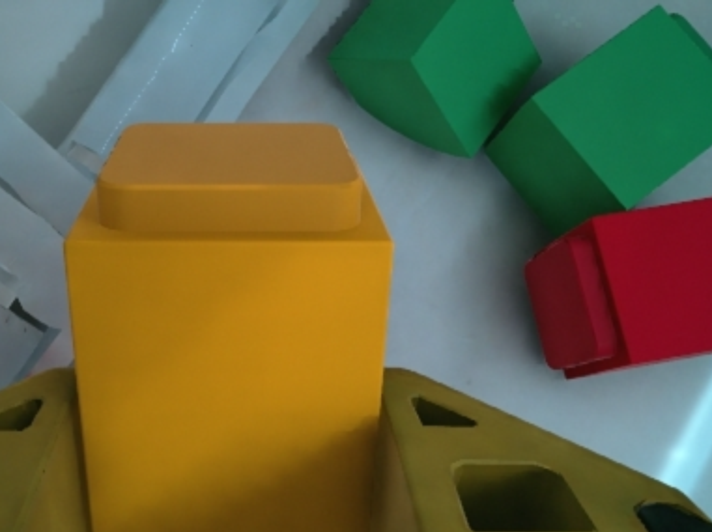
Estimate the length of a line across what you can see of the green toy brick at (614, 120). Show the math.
True size ≈ 3.2 cm
Edges: (573, 67), (663, 184)
Size in the image = sqrt((663 - 573)^2 + (184 - 67)^2) = 148 px
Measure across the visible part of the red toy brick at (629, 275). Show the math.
True size ≈ 3.2 cm
Edges: (618, 212), (646, 365)
Size in the image = sqrt((646 - 618)^2 + (365 - 212)^2) = 156 px
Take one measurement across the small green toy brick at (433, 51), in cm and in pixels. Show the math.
True size ≈ 4.3 cm
Edges: (368, 4), (509, 108)
Size in the image = sqrt((509 - 368)^2 + (108 - 4)^2) = 175 px
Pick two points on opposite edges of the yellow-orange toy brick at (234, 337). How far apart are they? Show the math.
True size ≈ 3.2 cm
Edges: (73, 337), (386, 337)
Size in the image = 386 - 73 = 313 px
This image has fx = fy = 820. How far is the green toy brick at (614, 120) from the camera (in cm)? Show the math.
Depth = focal length * true size / size in the image = 820 * 3.2 / 148 = 17.7 cm
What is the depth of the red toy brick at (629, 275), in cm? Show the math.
Depth = focal length * true size / size in the image = 820 * 3.2 / 156 = 16.8 cm
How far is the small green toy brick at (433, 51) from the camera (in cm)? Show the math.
Depth = focal length * true size / size in the image = 820 * 4.3 / 175 = 20.1 cm
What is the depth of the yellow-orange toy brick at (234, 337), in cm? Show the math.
Depth = focal length * true size / size in the image = 820 * 3.2 / 313 = 8.4 cm
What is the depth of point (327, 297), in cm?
8.1
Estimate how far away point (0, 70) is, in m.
0.21
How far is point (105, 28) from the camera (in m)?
0.21
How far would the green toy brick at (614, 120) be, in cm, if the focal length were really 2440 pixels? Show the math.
Depth = focal length * true size / size in the image = 2440 * 3.2 / 148 = 52.8 cm
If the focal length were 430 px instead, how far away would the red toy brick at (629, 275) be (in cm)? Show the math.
Depth = focal length * true size / size in the image = 430 * 3.2 / 156 = 8.8 cm
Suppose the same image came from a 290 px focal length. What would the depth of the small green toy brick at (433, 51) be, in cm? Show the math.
Depth = focal length * true size / size in the image = 290 * 4.3 / 175 = 7.1 cm
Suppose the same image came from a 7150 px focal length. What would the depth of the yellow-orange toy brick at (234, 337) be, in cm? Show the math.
Depth = focal length * true size / size in the image = 7150 * 3.2 / 313 = 73.1 cm
